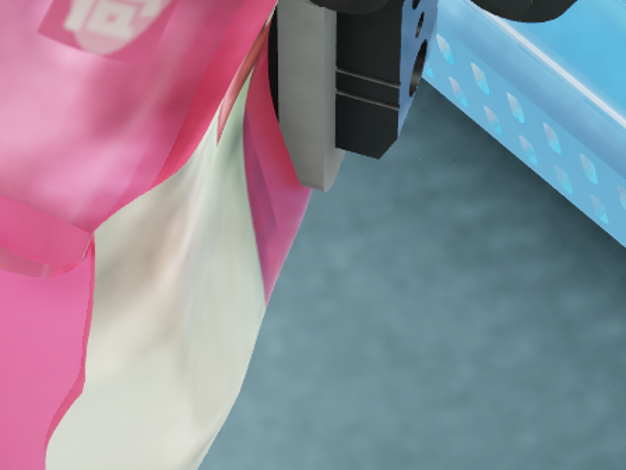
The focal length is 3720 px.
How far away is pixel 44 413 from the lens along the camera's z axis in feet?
1.254

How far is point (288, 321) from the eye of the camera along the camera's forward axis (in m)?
0.588

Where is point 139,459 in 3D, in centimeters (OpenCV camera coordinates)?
(-1.8, 2.4, 39.0)

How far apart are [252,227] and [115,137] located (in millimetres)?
27

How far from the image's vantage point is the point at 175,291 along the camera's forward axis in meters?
0.372

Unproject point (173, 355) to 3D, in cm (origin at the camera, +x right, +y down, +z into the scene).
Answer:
(-1.4, 1.2, 37.7)

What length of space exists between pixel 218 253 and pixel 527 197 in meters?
0.220

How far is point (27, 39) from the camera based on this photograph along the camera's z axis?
0.376 meters

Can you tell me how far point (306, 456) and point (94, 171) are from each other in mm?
212

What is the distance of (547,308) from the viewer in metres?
0.589

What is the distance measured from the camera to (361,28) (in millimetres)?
382

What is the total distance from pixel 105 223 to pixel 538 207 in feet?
0.828

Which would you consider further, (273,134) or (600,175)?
(600,175)

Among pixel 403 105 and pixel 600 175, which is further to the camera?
pixel 600 175

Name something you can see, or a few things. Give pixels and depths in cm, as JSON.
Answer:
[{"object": "pouch", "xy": [104, 90], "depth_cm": 37.4}, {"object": "blue basket", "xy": [563, 115], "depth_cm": 48.8}]

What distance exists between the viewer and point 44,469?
393 millimetres

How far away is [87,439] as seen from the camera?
1.265 ft
